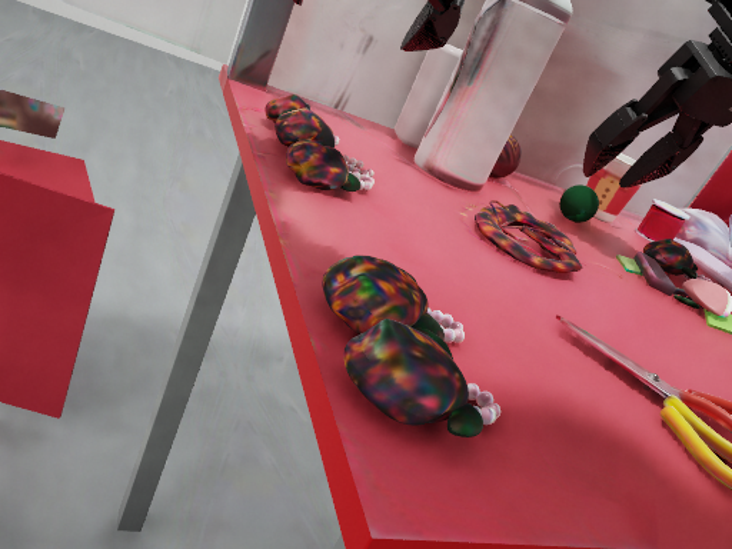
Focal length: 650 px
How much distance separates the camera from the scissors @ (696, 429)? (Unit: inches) Depth: 15.0 inches.
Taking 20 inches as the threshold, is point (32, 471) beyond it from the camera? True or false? true
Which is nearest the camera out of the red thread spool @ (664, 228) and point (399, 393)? Closer: point (399, 393)
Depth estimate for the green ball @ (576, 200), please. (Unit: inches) Depth: 29.6 inches.
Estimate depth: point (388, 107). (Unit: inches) 31.7 inches from the camera.
